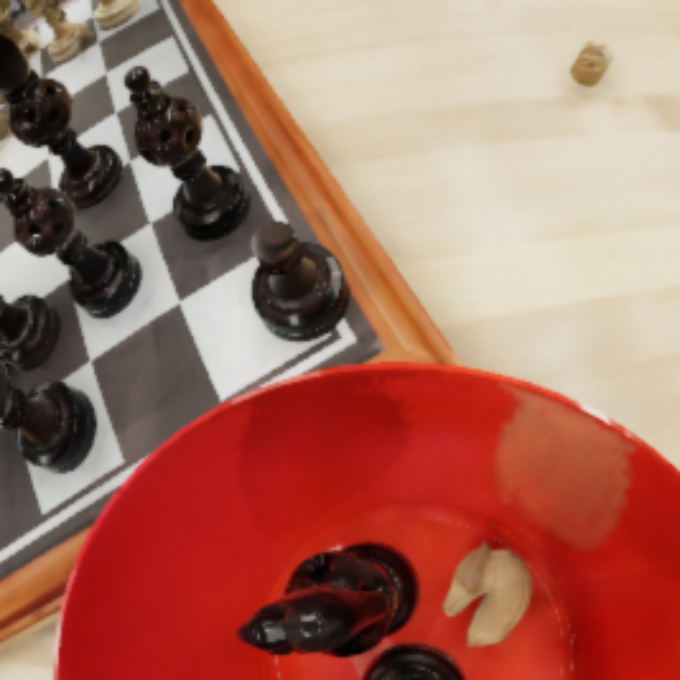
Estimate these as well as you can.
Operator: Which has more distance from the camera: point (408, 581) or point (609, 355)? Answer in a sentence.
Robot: Point (609, 355) is further.
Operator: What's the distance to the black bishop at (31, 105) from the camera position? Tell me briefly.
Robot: 15.8 cm, roughly.
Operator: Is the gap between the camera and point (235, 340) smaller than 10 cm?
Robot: No
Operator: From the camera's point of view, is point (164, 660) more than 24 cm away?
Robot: No
